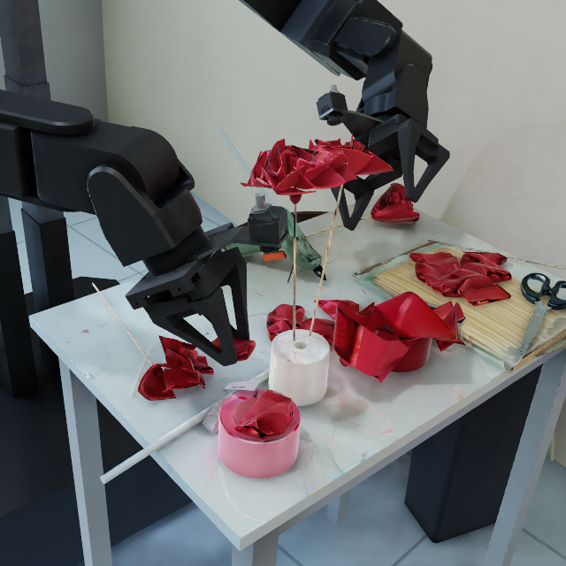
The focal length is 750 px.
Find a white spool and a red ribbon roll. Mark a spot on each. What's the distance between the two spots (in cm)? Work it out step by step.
White spool: at (306, 373), depth ≈ 73.4 cm
Red ribbon roll: at (407, 320), depth ≈ 76.0 cm
Gap across the image ≈ 11.5 cm
Depth gap = 76.0 - 73.4 = 2.6 cm
Straight-line distance = √(gap across the image² + depth gap²) = √(11.5² + 2.6²) = 11.8 cm
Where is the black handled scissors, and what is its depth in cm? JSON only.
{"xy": [536, 323], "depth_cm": 86.2}
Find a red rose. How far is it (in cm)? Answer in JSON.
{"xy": [196, 364], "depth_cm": 76.8}
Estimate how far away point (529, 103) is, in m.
1.532
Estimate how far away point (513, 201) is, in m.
1.627
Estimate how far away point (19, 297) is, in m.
1.355
